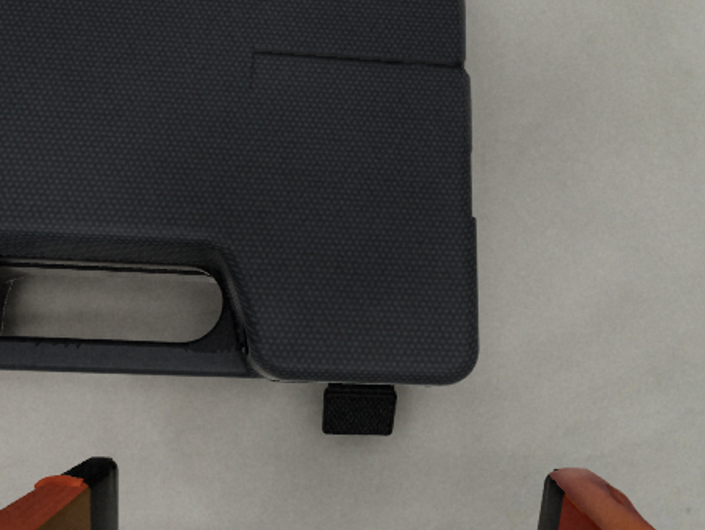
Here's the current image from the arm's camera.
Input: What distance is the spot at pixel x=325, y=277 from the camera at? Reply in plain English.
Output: It's 163 mm away.
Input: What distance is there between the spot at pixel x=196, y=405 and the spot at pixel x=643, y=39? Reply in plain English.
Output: roughly 276 mm
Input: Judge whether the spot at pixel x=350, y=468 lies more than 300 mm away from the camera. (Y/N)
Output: N.
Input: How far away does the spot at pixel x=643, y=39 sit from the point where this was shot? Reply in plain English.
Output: Looks like 254 mm.
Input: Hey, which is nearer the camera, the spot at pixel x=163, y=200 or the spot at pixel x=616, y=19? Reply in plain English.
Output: Looks like the spot at pixel x=163, y=200.
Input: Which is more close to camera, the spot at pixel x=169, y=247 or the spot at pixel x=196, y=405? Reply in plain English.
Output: It's the spot at pixel x=169, y=247.
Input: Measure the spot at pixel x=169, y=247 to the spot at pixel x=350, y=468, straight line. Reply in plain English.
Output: The distance is about 115 mm.
